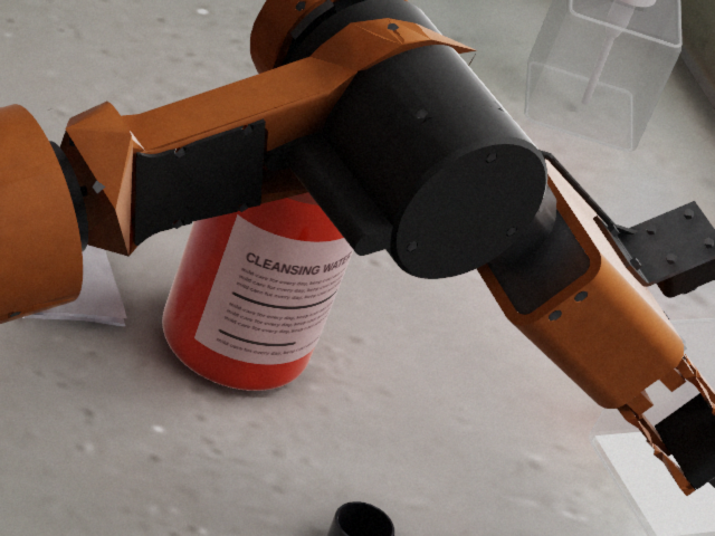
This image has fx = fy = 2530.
How far would I have to move to get from the small clear bottle at <570, 86> to point <264, 223> in a straight line, in inches? -> 13.1 inches or so.
Of the small clear bottle at <570, 86> and point <361, 242>, which has the smaller depth? -> It looks like point <361, 242> is nearer.
What's the z-distance of point <264, 223> from the camera, in inches? -> Point <264, 223> sits about 41.4 inches away.
Compared with point <329, 448>, is point <506, 240> closer to the camera? Reply YES or NO. -> YES.
Tell me if point <146, 515> is nearer to the camera than 30 inches. Reply YES or NO. -> NO.
Say the depth of point <400, 283>. Measure in inches. -> Its depth is about 47.6 inches.
